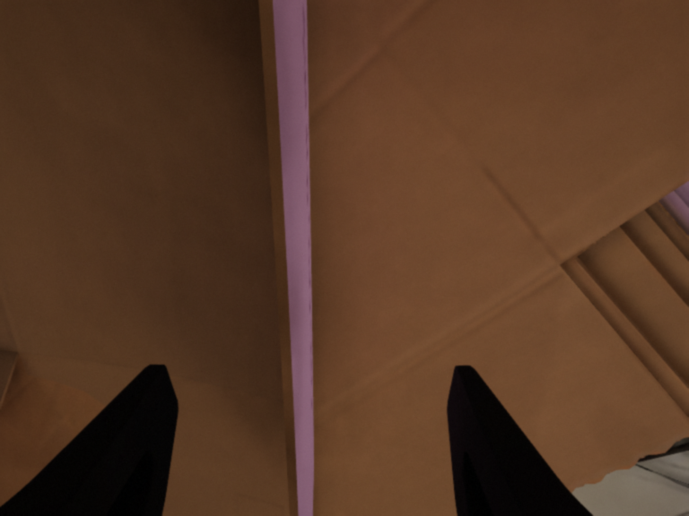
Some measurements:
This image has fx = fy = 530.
the surface at column 20, row 103 range from camera: 199 millimetres
additional distance the surface at column 588, row 466 beyond the surface at column 451, row 64: 63 millimetres
farther of the surface at column 520, row 215 and the surface at column 62, row 452: the surface at column 520, row 215
the surface at column 382, row 451 range from camera: 250 millimetres
